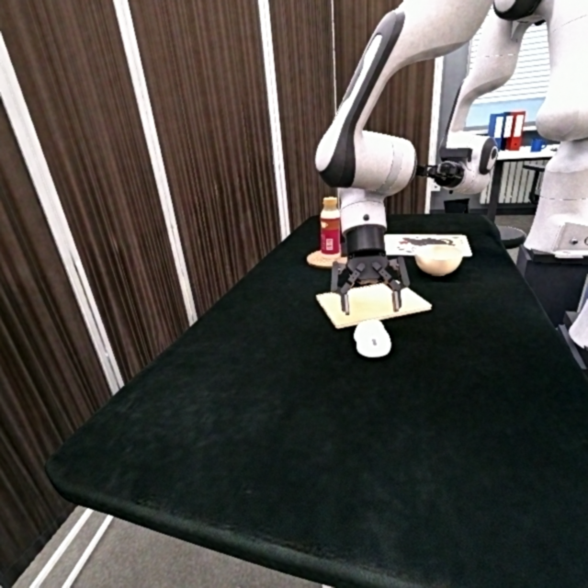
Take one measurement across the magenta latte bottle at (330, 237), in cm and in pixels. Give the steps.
Real size ~ 15.6 cm
Opposite edges: (330, 205), (330, 258)
Size in pixels = 258 - 205 = 53 px
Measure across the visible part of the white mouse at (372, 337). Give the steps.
Real size ~ 6.0 cm
Opposite edges: (356, 342), (388, 334)
Size in pixels = sqrt((388 - 356)**2 + (342 - 334)**2) = 33 px
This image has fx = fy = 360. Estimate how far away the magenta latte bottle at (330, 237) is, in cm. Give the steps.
Depth = focal length * real size / size in pixels = 360 * 15.6 / 53 = 106.0 cm
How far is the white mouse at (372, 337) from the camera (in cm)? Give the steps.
Depth = focal length * real size / size in pixels = 360 * 6.0 / 33 = 65.5 cm
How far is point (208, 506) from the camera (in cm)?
40.8
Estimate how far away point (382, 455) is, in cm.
45.0
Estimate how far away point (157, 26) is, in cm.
129.3
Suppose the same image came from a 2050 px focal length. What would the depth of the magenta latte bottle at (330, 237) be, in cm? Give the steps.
Depth = focal length * real size / size in pixels = 2050 * 15.6 / 53 = 603.4 cm
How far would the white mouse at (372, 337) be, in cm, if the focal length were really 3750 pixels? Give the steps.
Depth = focal length * real size / size in pixels = 3750 * 6.0 / 33 = 681.8 cm
